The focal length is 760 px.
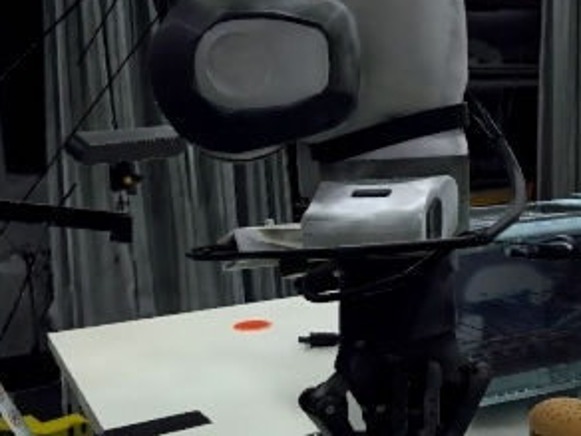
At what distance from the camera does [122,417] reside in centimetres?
85.8

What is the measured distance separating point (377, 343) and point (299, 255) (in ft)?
0.439

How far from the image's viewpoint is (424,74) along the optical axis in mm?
408

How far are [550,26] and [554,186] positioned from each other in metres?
0.371

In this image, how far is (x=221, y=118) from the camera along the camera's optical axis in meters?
0.393

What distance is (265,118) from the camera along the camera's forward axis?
15.48 inches

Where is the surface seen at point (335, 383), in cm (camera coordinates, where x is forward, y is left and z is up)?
(44.1, -2.6, -9.7)

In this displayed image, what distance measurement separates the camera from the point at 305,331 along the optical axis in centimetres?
120.1

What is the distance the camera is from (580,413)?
0.636 m

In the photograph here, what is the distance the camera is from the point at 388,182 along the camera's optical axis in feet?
1.348

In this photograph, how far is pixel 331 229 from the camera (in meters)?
0.378

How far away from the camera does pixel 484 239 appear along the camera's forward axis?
292mm

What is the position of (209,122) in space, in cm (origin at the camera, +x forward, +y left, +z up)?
(39.7, 4.1, 4.8)

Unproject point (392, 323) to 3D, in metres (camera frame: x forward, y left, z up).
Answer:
(0.427, -0.058, -0.060)
